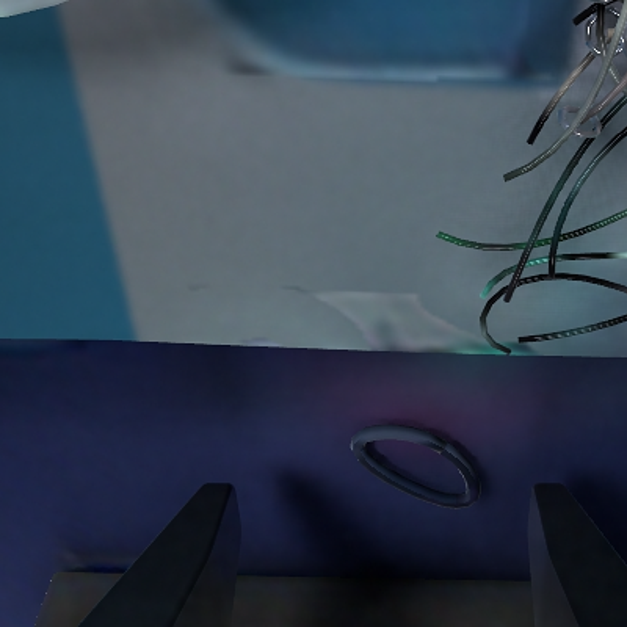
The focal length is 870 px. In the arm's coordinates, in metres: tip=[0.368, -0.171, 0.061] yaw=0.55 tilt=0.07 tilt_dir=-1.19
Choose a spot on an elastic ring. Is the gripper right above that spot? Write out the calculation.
Elastic ring: at (359, 453)
Going straight down, the gripper lands at: (386, 455)
Offset right in the image ≈ -0.004 m
Offset up in the image ≈ 0.003 m
Image right, in the arm's axes = (cos(yaw), sin(yaw)) = (cos(0.55), sin(0.55)) = (0.853, 0.523)
Image up, in the arm's axes = (-sin(yaw), cos(yaw)) = (-0.523, 0.853)
Move = offset right * image right + offset up * image up = -0.004 * (0.853, 0.523) + 0.003 * (-0.523, 0.853) = (-0.005, 0.000) m
Goal = tip + move = (0.368, -0.171) + (-0.005, 0.000) = (0.363, -0.171) m
Distance to move = sqrt((-0.005)^2 + 0.000^2) = 0.005 m
Lined up (within 0.02 m)? 0.005 < 0.02, so yes
